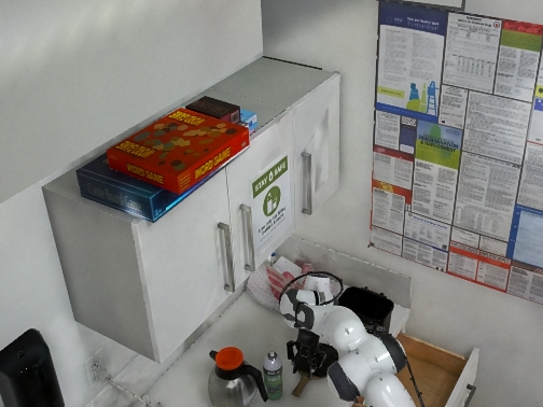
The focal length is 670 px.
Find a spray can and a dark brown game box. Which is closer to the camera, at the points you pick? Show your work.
Spray can: at (269, 367), depth ≈ 217.6 cm
Dark brown game box: at (230, 109), depth ≈ 179.0 cm
Compare the depths: 179.0 < 217.6
Closer to the camera: dark brown game box
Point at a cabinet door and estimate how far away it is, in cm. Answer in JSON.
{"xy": [199, 225], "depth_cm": 177.9}
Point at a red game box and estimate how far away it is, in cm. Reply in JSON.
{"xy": [194, 148], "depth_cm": 160.6}
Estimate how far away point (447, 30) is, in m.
2.026
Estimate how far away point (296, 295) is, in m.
2.102
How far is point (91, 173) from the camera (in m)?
1.608
